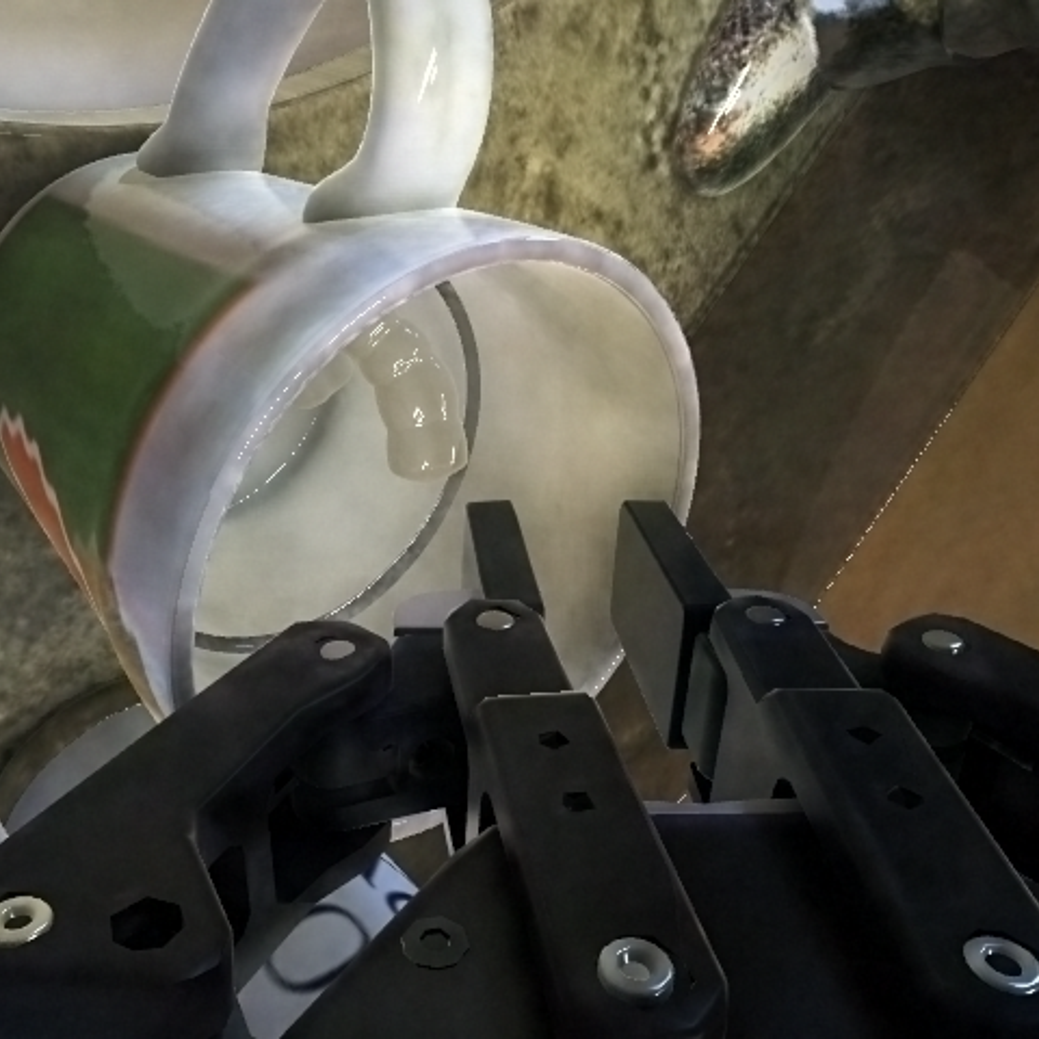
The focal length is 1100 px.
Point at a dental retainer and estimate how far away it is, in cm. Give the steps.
Pixel: (414, 442)
Edges: (379, 409), (454, 378)
Apparent size = √((454 − 379)² + (409 − 378)²) = 81 px
Actual size ≈ 1.5 cm
Distance = focal length × actual size / apparent size = 1100 × 1.5 / 81 = 20.4 cm
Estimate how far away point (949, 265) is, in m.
0.297
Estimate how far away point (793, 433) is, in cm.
30.3
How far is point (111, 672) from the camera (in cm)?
25.9
